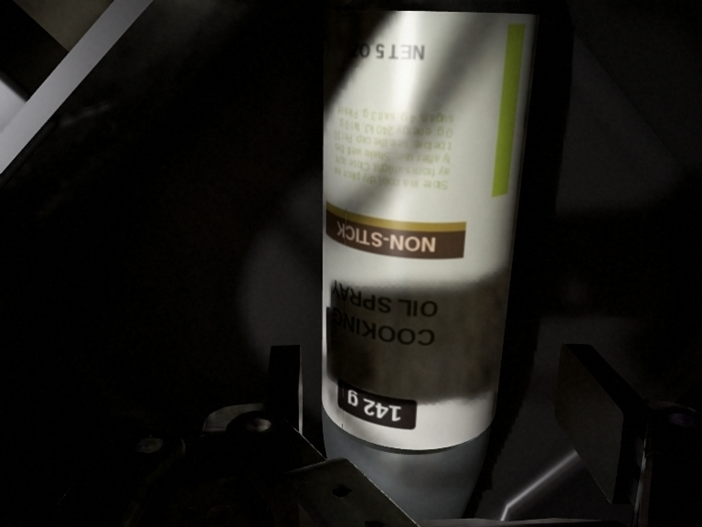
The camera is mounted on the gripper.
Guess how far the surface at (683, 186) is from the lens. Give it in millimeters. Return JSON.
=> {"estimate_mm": 209}
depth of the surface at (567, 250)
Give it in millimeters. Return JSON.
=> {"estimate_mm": 220}
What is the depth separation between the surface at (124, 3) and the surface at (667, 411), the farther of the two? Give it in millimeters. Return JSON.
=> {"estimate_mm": 52}
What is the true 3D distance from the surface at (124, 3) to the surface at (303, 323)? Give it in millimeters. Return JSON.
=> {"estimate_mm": 157}
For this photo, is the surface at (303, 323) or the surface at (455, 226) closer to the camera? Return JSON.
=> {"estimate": "surface at (455, 226)"}
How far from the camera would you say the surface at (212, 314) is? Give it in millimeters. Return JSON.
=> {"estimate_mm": 221}
